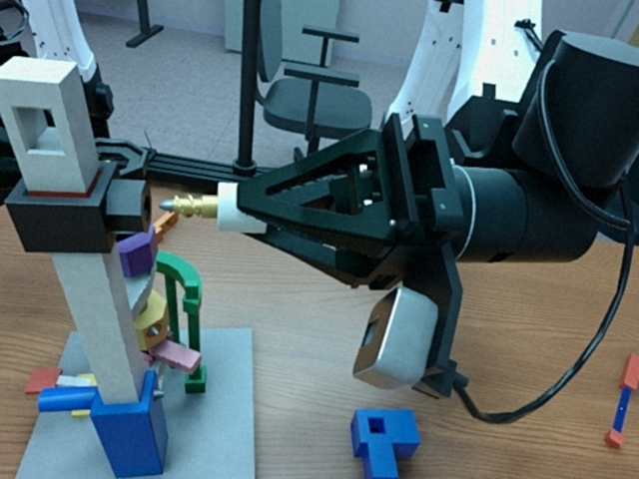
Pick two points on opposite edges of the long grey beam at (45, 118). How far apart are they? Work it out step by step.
Real span ≈ 5.8 cm
Edge pixels: (32, 59), (62, 197)
Span in pixels = √((62 - 32)² + (197 - 59)²) = 141 px
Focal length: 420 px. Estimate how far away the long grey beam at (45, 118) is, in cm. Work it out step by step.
Distance from the camera = focal length · real span / span in pixels = 420 · 5.8 / 141 = 17.3 cm
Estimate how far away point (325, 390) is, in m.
0.470
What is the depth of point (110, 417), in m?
0.298
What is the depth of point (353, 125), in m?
1.653
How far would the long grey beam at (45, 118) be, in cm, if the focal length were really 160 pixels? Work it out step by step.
Distance from the camera = focal length · real span / span in pixels = 160 · 5.8 / 141 = 6.6 cm
